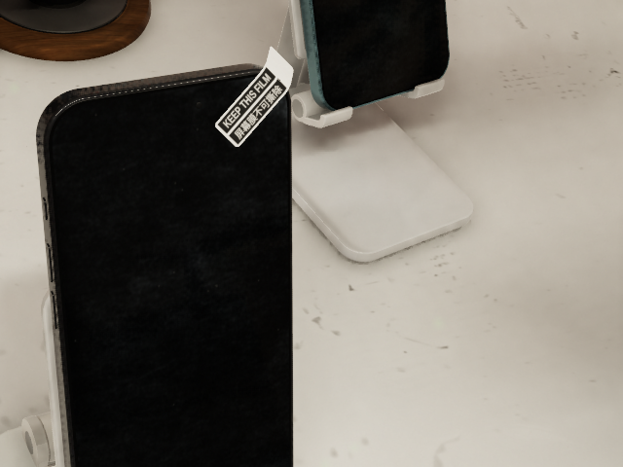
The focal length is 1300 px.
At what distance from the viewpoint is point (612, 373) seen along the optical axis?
539 millimetres

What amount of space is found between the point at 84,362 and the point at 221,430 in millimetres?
53

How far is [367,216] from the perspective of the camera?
0.568 metres

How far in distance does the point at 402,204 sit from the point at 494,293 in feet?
0.188

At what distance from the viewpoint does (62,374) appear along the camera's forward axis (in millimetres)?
356

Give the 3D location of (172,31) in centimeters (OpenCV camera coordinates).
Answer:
(-6.9, -10.1, 65.3)

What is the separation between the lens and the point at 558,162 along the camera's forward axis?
24.95 inches

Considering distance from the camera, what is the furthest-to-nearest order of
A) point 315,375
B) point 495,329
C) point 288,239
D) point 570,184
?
point 570,184 > point 495,329 > point 315,375 > point 288,239

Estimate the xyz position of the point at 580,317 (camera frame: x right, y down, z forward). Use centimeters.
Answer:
(11.5, 3.6, 55.9)

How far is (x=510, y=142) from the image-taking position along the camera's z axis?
2.094 ft

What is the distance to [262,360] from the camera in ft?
1.270

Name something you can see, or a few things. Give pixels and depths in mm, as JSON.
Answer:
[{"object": "black phone", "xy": [208, 161], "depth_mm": 354}]

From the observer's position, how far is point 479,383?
52.1 centimetres

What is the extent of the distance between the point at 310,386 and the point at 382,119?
16.5cm

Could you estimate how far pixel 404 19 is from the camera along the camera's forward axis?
0.561 metres

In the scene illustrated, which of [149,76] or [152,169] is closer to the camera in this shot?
[152,169]

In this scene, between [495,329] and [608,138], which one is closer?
[495,329]

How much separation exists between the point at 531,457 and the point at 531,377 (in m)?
0.041
